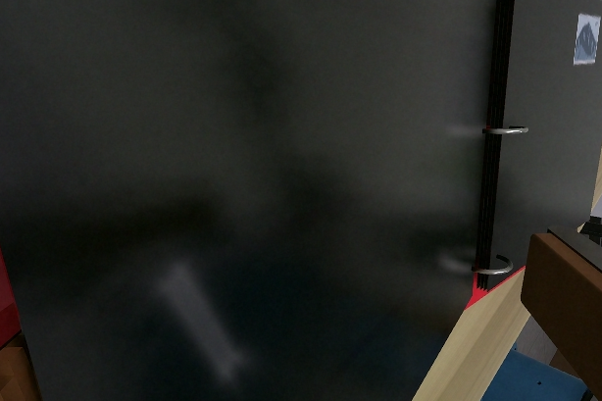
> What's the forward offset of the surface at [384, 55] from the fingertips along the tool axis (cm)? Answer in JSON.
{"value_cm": 4.6}
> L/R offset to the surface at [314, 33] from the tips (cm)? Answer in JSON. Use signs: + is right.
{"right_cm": -0.4}
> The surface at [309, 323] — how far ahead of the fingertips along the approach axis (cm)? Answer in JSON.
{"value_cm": 0.9}
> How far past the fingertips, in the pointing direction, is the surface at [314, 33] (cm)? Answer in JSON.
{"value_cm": 2.0}
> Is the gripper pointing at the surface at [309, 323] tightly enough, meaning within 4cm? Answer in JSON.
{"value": true}
